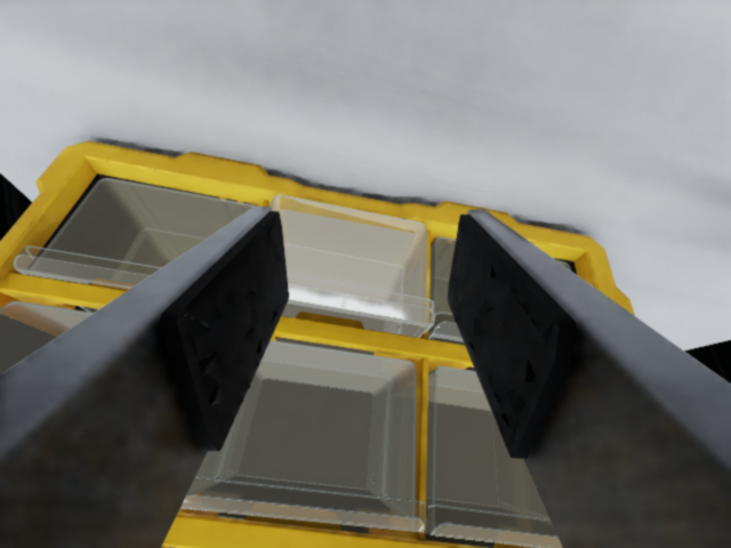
(1) Judge whether the point at [649, 267] lies more than 60 cm away from the camera.
Solution: nope
(2) Let me know how far beyond the point at [87, 444] the point at [579, 160] sits along the viewing direction. Use cm. Just the number.
Solution: 16.9
(3) Using depth, how far is the point at [579, 160] from the point at [649, 267] in cm? Just the number.
Solution: 16.4
(4) Checking: how far is the point at [564, 225] from my camera right now in cm? Just the number.
Solution: 24.8
